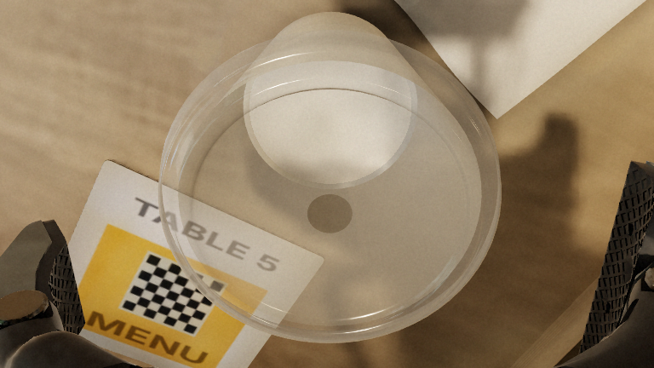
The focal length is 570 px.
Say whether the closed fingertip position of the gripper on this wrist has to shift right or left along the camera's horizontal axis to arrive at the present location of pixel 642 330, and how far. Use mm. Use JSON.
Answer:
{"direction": "right", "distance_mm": 37}

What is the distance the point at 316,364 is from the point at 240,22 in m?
0.192

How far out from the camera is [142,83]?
24.6 cm

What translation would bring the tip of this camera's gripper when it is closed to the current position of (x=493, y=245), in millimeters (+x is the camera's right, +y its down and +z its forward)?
(81, 24, 140)

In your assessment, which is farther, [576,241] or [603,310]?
[576,241]

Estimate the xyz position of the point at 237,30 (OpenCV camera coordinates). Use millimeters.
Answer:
(-37, -64, 236)

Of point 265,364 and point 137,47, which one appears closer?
point 137,47

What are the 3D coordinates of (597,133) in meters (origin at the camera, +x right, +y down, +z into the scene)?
(0.122, -0.023, 0.257)

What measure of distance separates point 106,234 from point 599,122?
238 millimetres

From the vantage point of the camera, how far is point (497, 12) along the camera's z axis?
0.229 meters

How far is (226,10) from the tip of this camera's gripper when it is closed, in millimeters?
125

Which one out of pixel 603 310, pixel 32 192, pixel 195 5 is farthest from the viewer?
pixel 32 192

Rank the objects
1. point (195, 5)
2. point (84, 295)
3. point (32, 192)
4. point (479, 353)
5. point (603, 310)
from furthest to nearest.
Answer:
point (479, 353), point (84, 295), point (32, 192), point (195, 5), point (603, 310)

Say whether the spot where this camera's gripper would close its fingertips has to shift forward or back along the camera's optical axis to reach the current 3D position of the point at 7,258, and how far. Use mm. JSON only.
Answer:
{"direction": "back", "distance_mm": 36}

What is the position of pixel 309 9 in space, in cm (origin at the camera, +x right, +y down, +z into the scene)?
(-0.7, -7.1, 23.2)

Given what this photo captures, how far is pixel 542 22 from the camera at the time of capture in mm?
231

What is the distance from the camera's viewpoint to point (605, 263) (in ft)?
0.377

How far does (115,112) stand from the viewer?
253 mm

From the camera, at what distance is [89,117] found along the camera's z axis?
254mm

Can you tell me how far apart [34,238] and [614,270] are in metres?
0.115

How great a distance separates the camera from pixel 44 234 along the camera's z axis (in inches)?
4.57

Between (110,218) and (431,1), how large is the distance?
178 millimetres

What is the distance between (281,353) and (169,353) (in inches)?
2.43

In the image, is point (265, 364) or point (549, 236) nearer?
point (549, 236)

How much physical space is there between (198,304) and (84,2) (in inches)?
6.15

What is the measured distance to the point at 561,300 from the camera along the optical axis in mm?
301

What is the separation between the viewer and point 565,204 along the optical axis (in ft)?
0.899
